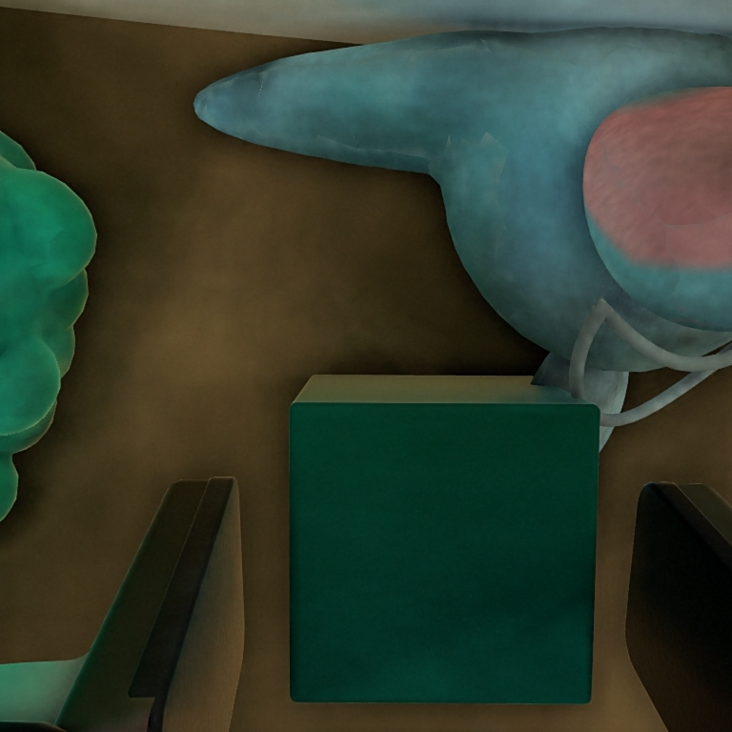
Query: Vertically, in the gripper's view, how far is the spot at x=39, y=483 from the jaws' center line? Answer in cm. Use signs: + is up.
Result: 0.1
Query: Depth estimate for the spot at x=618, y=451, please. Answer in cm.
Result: 10.5
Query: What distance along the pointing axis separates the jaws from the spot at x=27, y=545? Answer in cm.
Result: 1.6
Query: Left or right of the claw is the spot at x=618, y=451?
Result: right
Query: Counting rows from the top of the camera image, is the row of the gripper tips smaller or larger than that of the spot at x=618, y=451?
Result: Larger
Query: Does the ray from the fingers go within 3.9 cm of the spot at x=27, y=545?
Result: No
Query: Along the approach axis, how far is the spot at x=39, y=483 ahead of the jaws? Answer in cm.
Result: 1.8
